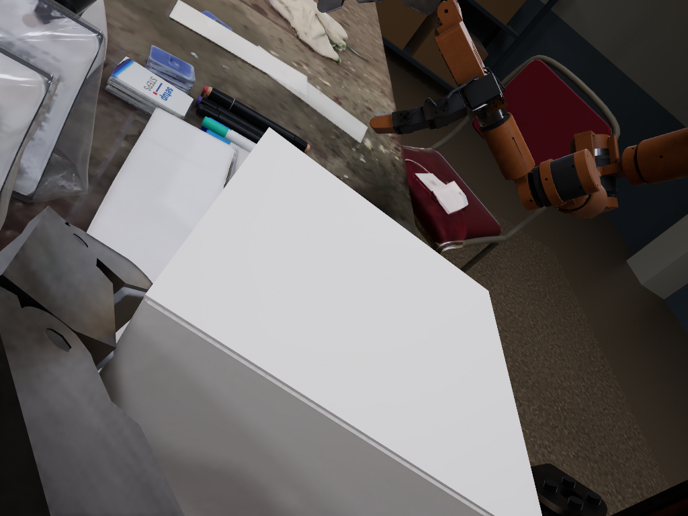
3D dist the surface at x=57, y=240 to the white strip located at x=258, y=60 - 87 cm
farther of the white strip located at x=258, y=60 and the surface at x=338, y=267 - The white strip located at x=258, y=60
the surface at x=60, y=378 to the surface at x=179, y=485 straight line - 8 cm
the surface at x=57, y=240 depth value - 12 cm
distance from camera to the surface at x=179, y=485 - 14 cm
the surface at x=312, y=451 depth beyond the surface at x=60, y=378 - 6 cm
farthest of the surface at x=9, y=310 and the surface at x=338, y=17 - The surface at x=338, y=17
